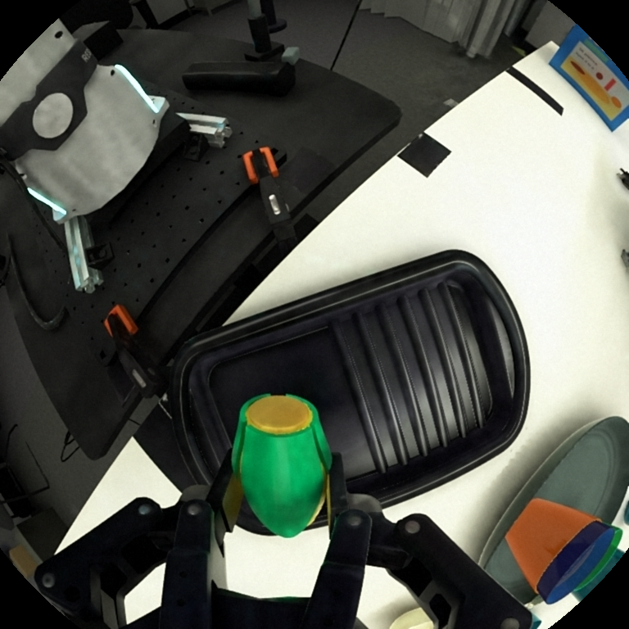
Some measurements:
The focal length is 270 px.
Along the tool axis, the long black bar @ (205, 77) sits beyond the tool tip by 181mm.
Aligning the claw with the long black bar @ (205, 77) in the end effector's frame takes 130mm left and 363mm up.
